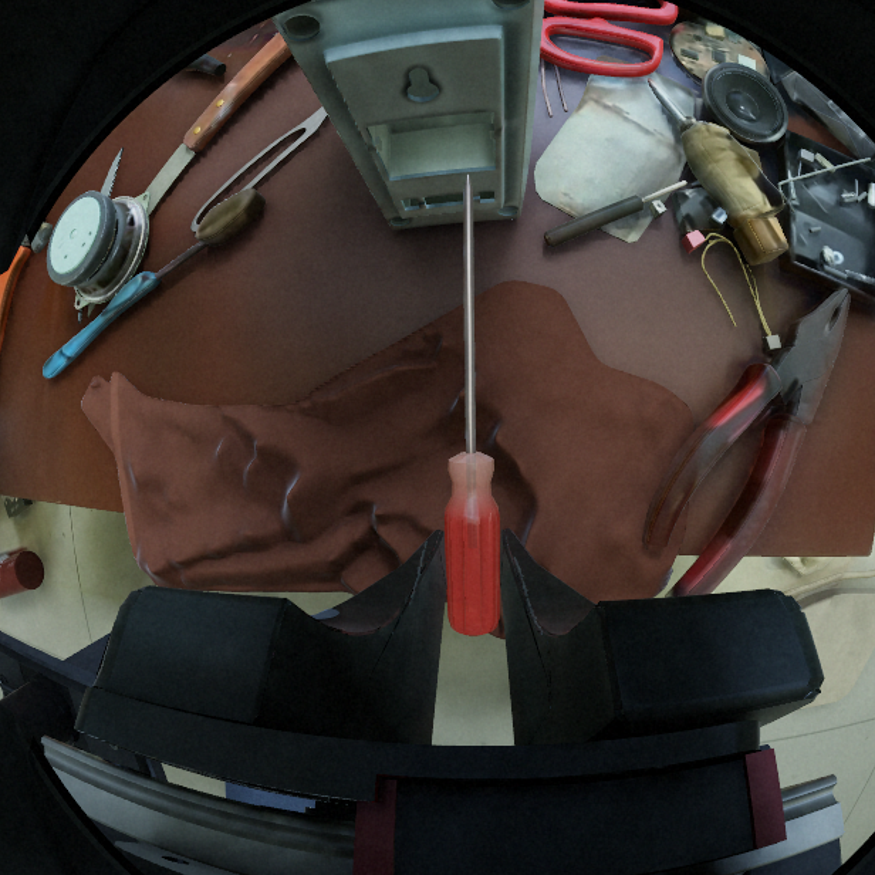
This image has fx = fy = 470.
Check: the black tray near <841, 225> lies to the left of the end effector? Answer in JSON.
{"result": false}
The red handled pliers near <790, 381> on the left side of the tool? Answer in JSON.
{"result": false}
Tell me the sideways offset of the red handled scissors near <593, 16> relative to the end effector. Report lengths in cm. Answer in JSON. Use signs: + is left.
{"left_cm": -7.0}
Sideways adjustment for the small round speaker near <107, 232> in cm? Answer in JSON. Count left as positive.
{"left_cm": 21.8}
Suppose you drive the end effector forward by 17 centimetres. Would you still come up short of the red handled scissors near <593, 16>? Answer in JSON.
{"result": true}
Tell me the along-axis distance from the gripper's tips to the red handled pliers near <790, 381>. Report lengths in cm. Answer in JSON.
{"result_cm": 9.2}
